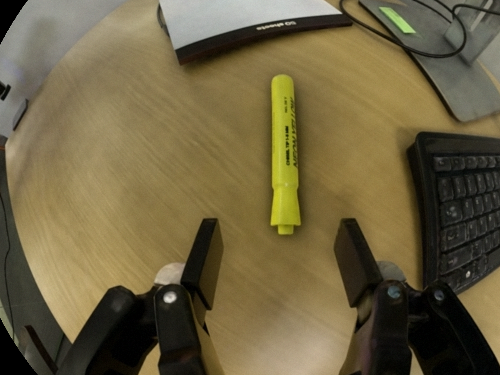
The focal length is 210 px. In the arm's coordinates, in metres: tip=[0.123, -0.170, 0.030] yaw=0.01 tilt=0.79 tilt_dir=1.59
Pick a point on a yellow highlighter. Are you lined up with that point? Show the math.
Yellow highlighter: at (280, 166)
Where the gripper would land, going straight down: (277, 230)
Offset right in the picture: about 0.002 m
Offset up in the picture: about 0.039 m
Picture right, in the arm's axes = (cos(yaw), sin(yaw)) = (cos(0.01), sin(0.01)) = (1.000, 0.010)
Picture up, in the arm's axes = (-sin(yaw), cos(yaw)) = (-0.010, 1.000)
Move = offset right * picture right + offset up * picture up = 0.002 * (1.000, 0.010) + 0.039 * (-0.010, 1.000) = (0.002, 0.039) m
New position = tip + move = (0.123, -0.170) + (0.002, 0.039) = (0.125, -0.131) m
Length of the move = sqrt(0.002^2 + 0.039^2) = 0.039 m
Lined up (within 0.02 m)? 0.039 >= 0.02, so no
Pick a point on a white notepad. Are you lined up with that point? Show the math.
White notepad: at (243, 13)
Where the gripper would land, going straight down: (277, 230)
Offset right in the picture: about -0.036 m
Offset up in the picture: about 0.236 m
Picture right, in the arm's axes = (cos(yaw), sin(yaw)) = (cos(0.01), sin(0.01)) = (1.000, 0.010)
Picture up, in the arm's axes = (-sin(yaw), cos(yaw)) = (-0.010, 1.000)
Move = offset right * picture right + offset up * picture up = -0.036 * (1.000, 0.010) + 0.236 * (-0.010, 1.000) = (-0.038, 0.236) m
New position = tip + move = (0.123, -0.170) + (-0.038, 0.236) = (0.085, 0.066) m
Length of the move = sqrt((-0.038)^2 + 0.236^2) = 0.239 m
Lined up (within 0.02 m)? 0.239 >= 0.02, so no
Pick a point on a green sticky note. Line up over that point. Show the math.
Green sticky note: at (405, 27)
Where the gripper would land, going straight down: (277, 230)
Offset right in the picture: about 0.186 m
Offset up in the picture: about 0.253 m
Picture right, in the arm's axes = (cos(yaw), sin(yaw)) = (cos(0.01), sin(0.01)) = (1.000, 0.010)
Picture up, in the arm's axes = (-sin(yaw), cos(yaw)) = (-0.010, 1.000)
Move = offset right * picture right + offset up * picture up = 0.186 * (1.000, 0.010) + 0.253 * (-0.010, 1.000) = (0.183, 0.255) m
New position = tip + move = (0.123, -0.170) + (0.183, 0.255) = (0.306, 0.085) m
Length of the move = sqrt(0.183^2 + 0.255^2) = 0.314 m
Lined up already (within 0.02 m)? 0.314 >= 0.02, so no
